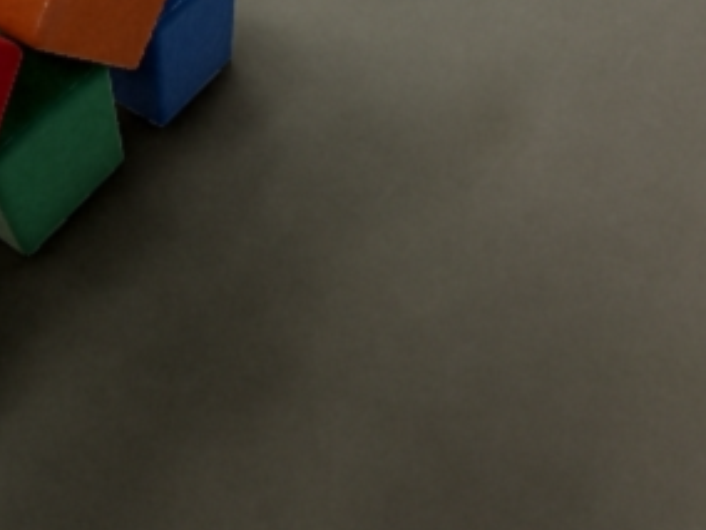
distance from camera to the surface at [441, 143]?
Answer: 22.7 centimeters.
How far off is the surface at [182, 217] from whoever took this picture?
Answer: 18.7 centimeters.
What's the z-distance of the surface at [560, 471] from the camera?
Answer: 18.2 centimeters.
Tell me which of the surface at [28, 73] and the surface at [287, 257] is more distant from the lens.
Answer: The surface at [287, 257].
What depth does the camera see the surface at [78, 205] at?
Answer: 17.7 centimeters.
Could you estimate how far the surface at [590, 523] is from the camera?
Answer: 17.8 centimeters.
